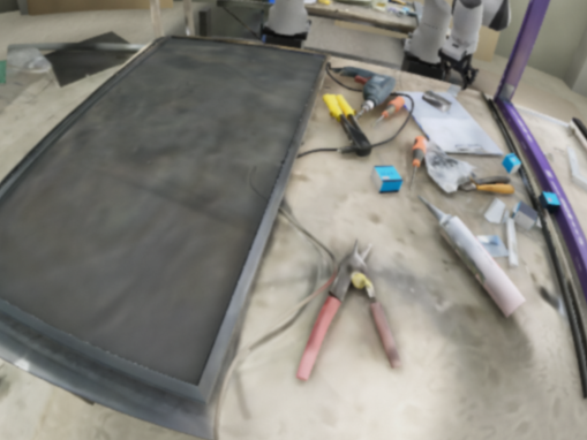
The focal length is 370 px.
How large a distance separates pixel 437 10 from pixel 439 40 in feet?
0.398

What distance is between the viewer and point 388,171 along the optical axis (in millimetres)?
767

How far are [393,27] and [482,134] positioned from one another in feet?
3.595

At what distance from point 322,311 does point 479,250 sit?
0.321 m

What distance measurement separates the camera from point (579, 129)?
3.541 ft

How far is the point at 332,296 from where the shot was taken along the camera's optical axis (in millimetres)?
587

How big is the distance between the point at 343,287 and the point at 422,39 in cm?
108.8

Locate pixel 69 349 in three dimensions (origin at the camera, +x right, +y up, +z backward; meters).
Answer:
(-0.336, -0.200, -0.467)

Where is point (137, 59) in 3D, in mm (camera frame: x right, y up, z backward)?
(-502, 527, -1054)

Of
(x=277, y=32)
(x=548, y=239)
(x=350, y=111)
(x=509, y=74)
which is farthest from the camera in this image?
(x=277, y=32)

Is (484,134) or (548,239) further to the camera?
(484,134)

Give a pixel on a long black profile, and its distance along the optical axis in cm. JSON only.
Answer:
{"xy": [578, 128], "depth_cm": 108.6}

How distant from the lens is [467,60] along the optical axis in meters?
0.991

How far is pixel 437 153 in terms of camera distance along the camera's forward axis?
0.852 metres

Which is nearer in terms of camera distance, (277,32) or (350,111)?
(350,111)

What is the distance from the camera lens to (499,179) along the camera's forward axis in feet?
2.742

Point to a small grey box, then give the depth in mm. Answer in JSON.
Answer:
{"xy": [527, 217], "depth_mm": 729}

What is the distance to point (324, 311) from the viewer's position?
0.558m

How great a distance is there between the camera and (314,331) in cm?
53.6

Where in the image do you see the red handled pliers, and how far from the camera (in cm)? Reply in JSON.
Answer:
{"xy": [352, 268], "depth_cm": 61.7}
